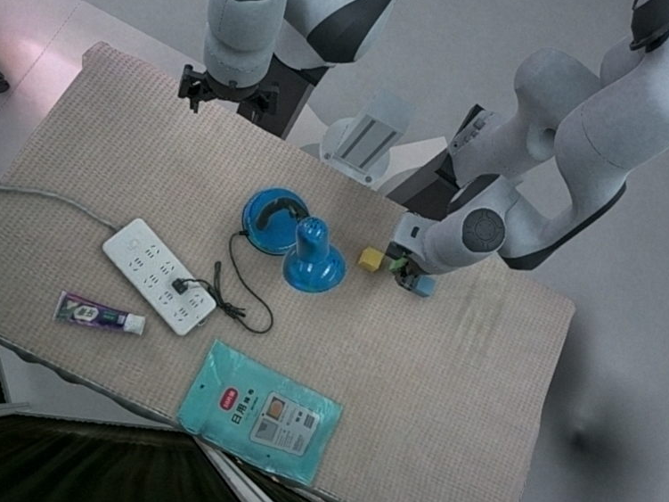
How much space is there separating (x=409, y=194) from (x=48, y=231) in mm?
859

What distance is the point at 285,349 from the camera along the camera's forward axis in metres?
1.150

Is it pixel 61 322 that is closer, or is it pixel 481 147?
pixel 61 322

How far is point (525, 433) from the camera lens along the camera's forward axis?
4.147ft

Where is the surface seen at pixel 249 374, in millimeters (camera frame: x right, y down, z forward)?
(-159, 231, 1100)

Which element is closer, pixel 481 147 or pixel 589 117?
pixel 589 117

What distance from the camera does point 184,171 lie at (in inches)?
45.81

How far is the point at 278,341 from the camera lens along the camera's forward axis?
114.9 centimetres

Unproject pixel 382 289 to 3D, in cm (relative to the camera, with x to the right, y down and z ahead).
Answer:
(10.0, 7.9, 123.7)

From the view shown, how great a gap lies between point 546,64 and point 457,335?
57.6 centimetres

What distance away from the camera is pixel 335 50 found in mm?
678

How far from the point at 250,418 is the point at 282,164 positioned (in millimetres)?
515

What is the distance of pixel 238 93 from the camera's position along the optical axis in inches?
30.60

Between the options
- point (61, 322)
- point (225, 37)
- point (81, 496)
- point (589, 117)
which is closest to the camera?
point (81, 496)

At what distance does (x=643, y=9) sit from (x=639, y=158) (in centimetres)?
17.7

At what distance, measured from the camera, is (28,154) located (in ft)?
3.544

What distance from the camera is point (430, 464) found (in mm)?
1189
